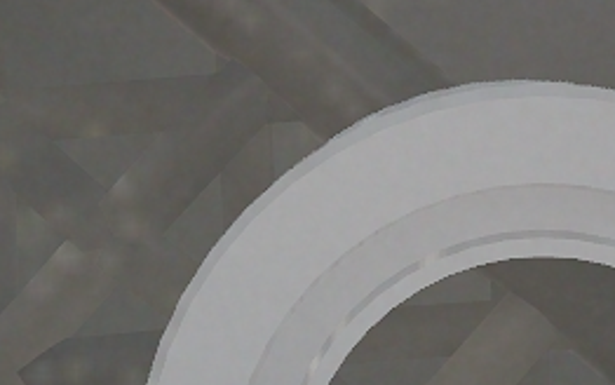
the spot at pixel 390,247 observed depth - 11.3 cm
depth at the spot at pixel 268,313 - 11.2 cm
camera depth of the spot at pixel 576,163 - 10.9 cm
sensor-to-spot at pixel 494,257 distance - 11.0 cm
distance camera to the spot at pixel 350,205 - 11.1 cm
